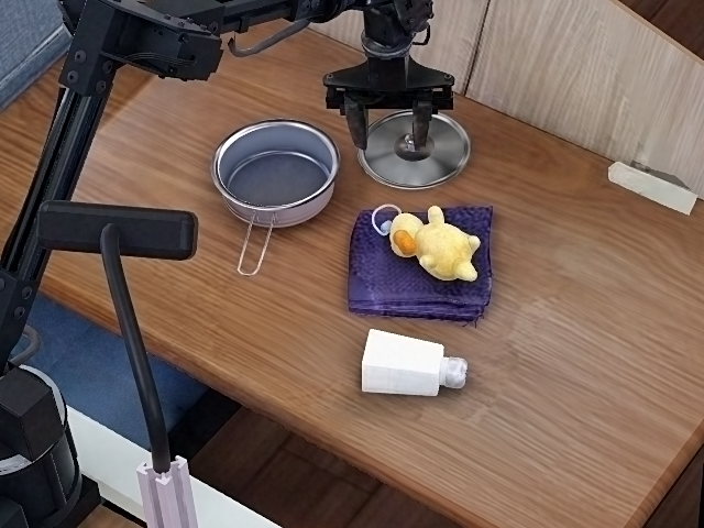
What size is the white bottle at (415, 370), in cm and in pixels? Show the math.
Physical span ≈ 7.6 cm
Edge pixels: (363, 359), (465, 381)
Span in the image = √((465 − 363)² + (381 − 359)²) = 104 px
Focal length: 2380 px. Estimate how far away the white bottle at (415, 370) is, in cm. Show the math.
Depth = focal length × physical span ÷ span in the image = 2380 × 7.6 ÷ 104 = 173.9 cm
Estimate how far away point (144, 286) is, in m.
1.814
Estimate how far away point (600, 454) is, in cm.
168.0
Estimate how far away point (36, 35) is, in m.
1.974
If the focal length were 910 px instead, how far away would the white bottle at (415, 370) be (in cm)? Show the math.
Depth = focal length × physical span ÷ span in the image = 910 × 7.6 ÷ 104 = 66.5 cm
